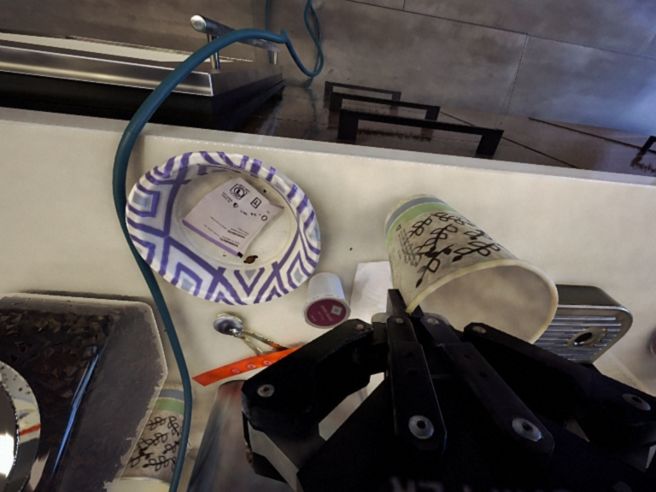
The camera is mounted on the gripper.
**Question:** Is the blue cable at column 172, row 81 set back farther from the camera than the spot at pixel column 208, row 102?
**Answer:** Nope

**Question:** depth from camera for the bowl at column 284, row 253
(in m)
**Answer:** 0.277

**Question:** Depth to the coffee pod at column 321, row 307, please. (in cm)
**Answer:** 26.9

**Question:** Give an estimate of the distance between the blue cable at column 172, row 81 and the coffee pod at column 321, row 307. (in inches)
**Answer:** 9.0

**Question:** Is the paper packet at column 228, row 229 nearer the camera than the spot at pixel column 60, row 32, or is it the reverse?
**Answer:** paper packet at column 228, row 229

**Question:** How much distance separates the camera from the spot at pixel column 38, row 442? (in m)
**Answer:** 0.192

